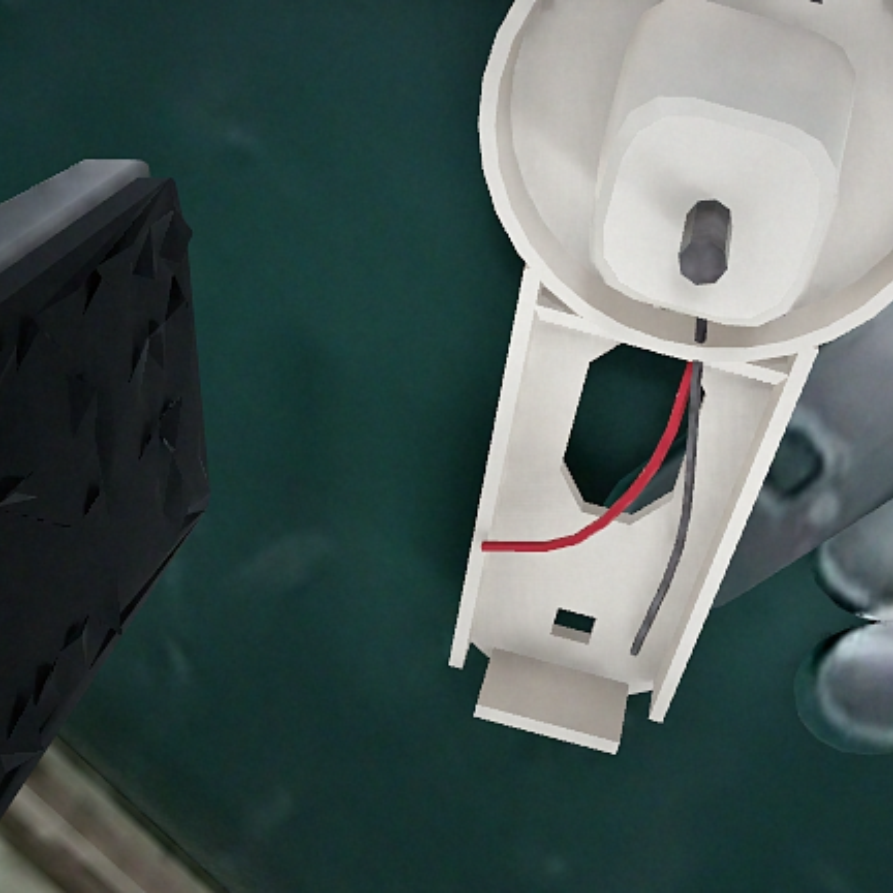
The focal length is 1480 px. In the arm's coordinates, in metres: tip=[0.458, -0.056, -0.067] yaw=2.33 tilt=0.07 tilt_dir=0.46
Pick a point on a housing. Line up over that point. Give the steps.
Housing: pixel (701, 201)
Where the gripper would land: (698, 254)
Offset right in the picture ≈ 0.001 m
Offset up in the picture ≈ 0.002 m
Picture right, in the arm's axes = (cos(yaw), sin(yaw)) = (cos(2.33), sin(2.33)) = (-0.688, 0.725)
Picture up, in the arm's axes = (-sin(yaw), cos(yaw)) = (-0.725, -0.688)
Move = offset right × picture right + offset up × picture up = 0.001 × (-0.688, 0.725) + 0.002 × (-0.725, -0.688) = (-0.002, -0.001) m
Target = tip + move = (0.458, -0.056) + (-0.002, -0.001) = (0.456, -0.057) m
Length of the move = √((-0.002)² + (-0.001)²) = 0.002 m
Lined up to begin with (within 0.02 m)? 0.002 < 0.02, so yes
